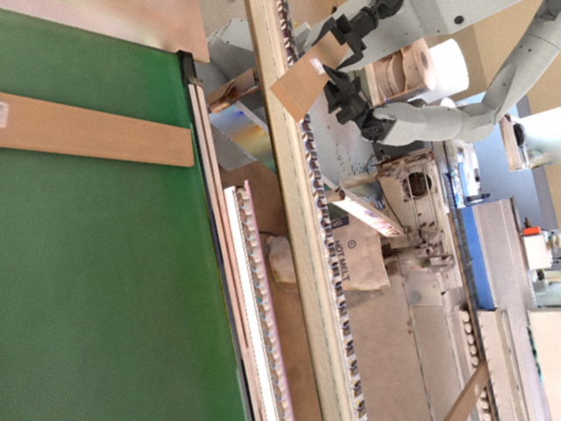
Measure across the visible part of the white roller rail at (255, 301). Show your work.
Real size ≈ 6.1 cm
Opposite edges: (245, 304), (271, 299)
Apparent size = sqrt((271 - 245)^2 + (304 - 299)^2) = 26 px
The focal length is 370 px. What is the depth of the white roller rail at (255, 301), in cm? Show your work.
Depth = focal length * real size / apparent size = 370 * 6.1 / 26 = 86.8 cm
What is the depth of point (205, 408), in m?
0.752
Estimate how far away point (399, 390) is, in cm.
203.1
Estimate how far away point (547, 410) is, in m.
1.621
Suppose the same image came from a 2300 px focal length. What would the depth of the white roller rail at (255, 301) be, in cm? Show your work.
Depth = focal length * real size / apparent size = 2300 * 6.1 / 26 = 539.6 cm
